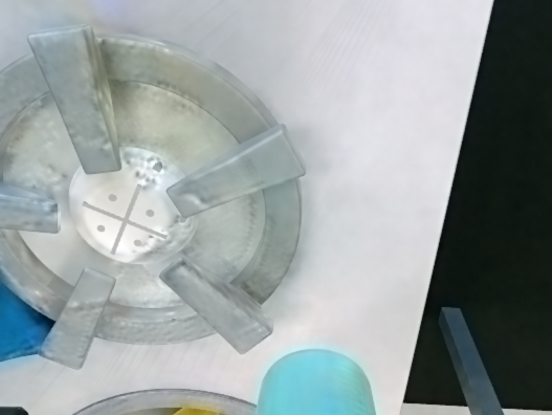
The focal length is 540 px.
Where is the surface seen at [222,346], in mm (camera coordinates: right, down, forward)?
(-24, 64, 251)

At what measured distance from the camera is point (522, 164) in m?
0.728

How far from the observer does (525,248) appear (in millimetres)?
790

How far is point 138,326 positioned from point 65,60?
0.382 feet

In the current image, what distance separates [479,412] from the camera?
665mm

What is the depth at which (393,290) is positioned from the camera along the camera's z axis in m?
0.233

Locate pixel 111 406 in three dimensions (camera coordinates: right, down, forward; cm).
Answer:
(-7.9, 9.7, 26.8)

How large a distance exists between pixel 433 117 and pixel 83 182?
131 mm

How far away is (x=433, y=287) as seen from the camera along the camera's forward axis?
2.720ft

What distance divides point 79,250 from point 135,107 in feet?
0.224

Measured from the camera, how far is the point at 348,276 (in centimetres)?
23.0

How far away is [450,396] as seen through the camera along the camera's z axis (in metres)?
0.934

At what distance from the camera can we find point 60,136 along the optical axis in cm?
20.4

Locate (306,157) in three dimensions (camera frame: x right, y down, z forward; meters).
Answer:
(0.012, -0.019, 0.206)

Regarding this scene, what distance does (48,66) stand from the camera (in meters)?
0.169
